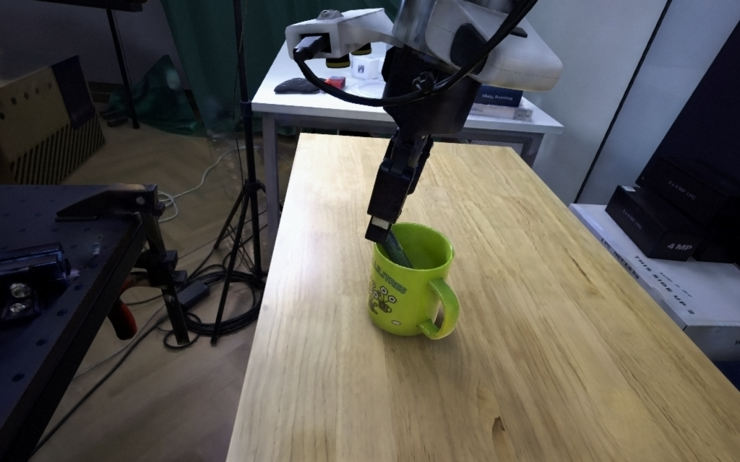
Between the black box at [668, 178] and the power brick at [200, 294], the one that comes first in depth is the black box.
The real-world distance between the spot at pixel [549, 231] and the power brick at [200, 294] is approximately 112.6 centimetres.
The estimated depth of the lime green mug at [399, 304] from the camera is 40.5 centimetres.
